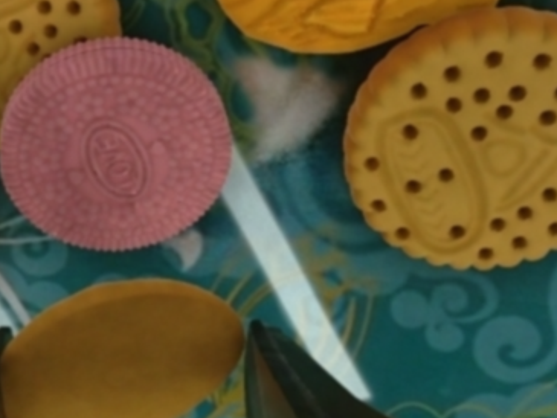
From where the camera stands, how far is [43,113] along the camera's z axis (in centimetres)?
15.1

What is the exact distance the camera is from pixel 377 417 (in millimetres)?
103

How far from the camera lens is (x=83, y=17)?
0.155m

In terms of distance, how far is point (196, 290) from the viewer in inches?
5.14

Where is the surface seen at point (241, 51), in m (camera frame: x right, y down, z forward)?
(-0.008, -0.030, 0.168)

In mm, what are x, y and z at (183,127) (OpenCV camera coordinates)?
(-18, -15, 160)

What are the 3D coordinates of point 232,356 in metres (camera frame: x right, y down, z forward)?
(-0.008, 0.025, 0.145)

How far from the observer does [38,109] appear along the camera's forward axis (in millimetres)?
150

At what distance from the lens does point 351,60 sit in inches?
6.58

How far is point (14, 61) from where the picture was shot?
0.521ft

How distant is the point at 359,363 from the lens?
0.190 metres

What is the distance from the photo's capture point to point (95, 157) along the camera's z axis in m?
0.159
